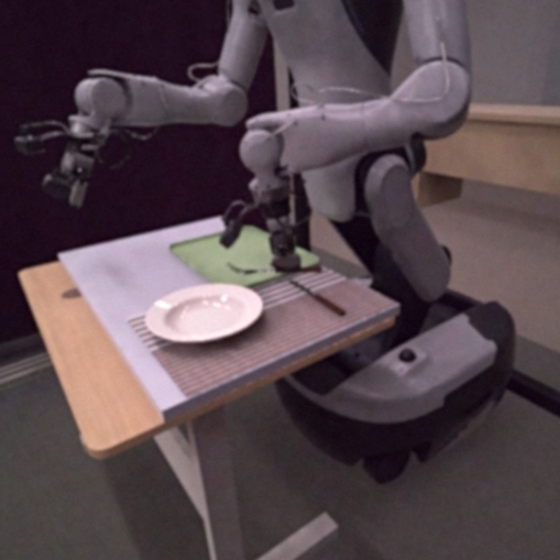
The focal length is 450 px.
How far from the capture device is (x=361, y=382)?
3.706ft

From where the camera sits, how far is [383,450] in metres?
1.136

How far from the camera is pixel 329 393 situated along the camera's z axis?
1.157 meters

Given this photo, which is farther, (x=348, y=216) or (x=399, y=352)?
(x=399, y=352)

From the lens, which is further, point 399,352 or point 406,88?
point 399,352

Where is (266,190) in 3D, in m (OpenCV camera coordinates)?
(-0.024, -0.166, 0.843)

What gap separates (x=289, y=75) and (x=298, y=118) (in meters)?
1.496

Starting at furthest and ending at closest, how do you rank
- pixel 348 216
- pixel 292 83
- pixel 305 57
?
1. pixel 292 83
2. pixel 348 216
3. pixel 305 57

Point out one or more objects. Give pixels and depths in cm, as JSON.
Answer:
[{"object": "white plate", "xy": [171, 320], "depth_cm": 86.1}]

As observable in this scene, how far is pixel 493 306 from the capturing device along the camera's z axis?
4.550ft

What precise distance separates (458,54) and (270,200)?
380 mm

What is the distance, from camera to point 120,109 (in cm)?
99.2

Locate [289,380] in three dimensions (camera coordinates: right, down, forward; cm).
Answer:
(2.8, 28.1, 127.1)

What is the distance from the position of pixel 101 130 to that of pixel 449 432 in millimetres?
1122

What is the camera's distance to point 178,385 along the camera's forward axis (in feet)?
2.320

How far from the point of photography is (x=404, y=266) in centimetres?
117.3

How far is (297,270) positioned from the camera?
37.33 inches

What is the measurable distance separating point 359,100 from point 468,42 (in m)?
0.274
